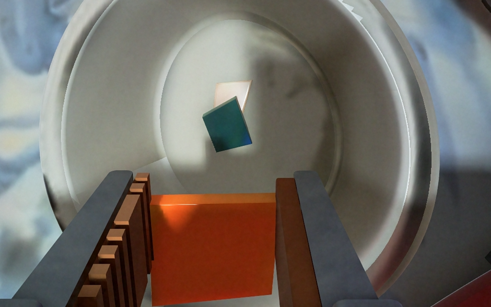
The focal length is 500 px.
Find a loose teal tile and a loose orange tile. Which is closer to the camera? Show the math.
Loose teal tile: pixel (231, 118), depth ≈ 16.8 cm
Loose orange tile: pixel (228, 240), depth ≈ 8.6 cm
Compare the depths: 8.6 < 16.8
Closer: loose orange tile
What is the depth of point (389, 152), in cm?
11.8
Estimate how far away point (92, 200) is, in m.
0.075
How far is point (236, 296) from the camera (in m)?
0.090
